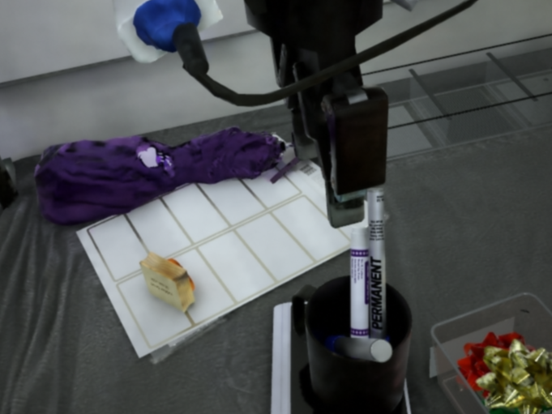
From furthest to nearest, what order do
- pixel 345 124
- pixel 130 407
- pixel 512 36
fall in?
pixel 512 36 → pixel 130 407 → pixel 345 124

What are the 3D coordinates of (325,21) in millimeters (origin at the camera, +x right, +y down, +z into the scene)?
(24, -89, 303)

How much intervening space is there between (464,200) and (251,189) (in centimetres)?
25.6

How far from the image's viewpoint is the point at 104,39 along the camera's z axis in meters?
0.80

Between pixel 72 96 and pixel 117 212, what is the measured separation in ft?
0.63

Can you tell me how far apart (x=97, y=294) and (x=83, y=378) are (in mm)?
107

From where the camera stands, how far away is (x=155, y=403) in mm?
591

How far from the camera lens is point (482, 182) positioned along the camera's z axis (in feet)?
2.55

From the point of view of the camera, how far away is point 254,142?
79.1 cm

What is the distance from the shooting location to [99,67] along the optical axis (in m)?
0.83

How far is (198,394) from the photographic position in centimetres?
59.5

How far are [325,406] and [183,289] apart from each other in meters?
0.19

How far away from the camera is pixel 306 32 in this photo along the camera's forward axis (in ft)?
1.01

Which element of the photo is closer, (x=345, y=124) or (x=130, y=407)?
(x=345, y=124)

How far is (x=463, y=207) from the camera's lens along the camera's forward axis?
2.461ft

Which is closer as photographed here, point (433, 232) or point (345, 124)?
point (345, 124)

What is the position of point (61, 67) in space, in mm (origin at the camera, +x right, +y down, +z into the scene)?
(-285, -185, 811)
